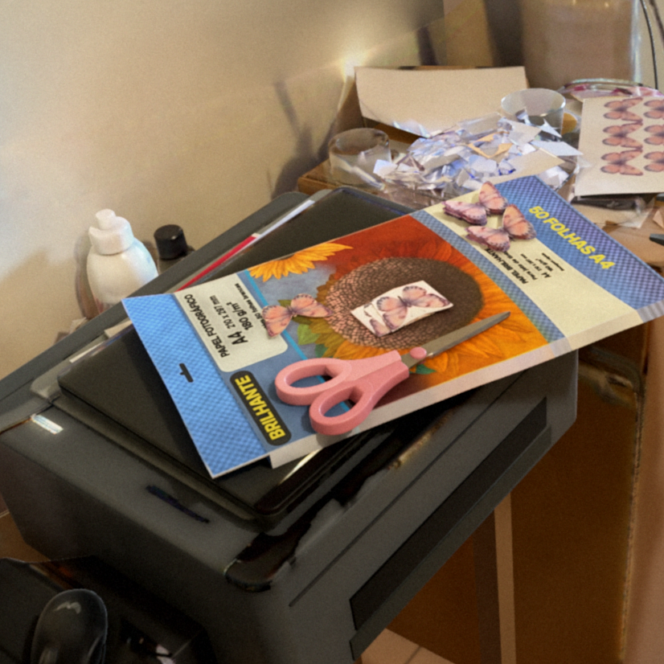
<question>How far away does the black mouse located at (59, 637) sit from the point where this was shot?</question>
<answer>0.719 metres</answer>
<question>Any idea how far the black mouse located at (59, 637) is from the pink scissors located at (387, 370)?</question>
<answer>0.300 metres</answer>
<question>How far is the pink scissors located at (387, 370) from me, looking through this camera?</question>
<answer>0.731 metres</answer>
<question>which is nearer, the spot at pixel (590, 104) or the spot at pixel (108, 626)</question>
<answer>the spot at pixel (108, 626)</answer>
